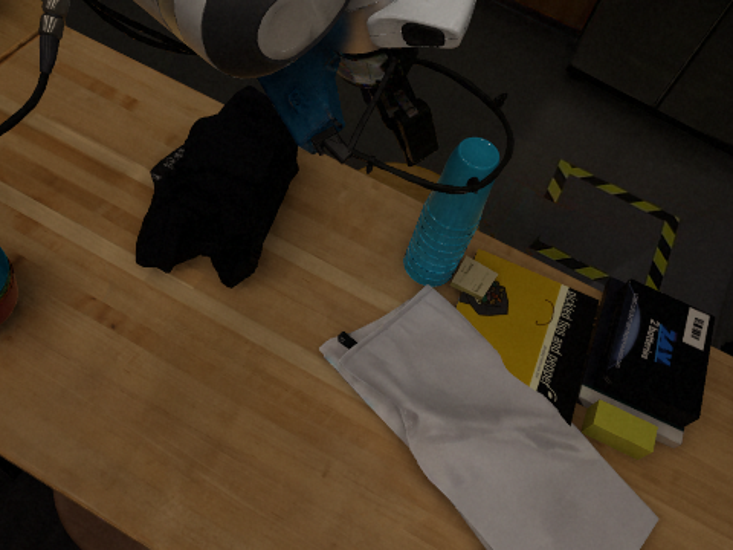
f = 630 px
| pixel [245, 232] / the black box at [665, 362] distance | 0.56 metres |
| the black cloth at [209, 182] to the white folded cloth at [556, 501] dist | 0.57 metres |
| range to the white folded cloth at [556, 501] | 0.74 metres |
| the black box at [665, 362] depth | 0.83 metres |
| the black cloth at [209, 182] z distance from camera | 0.80 metres |
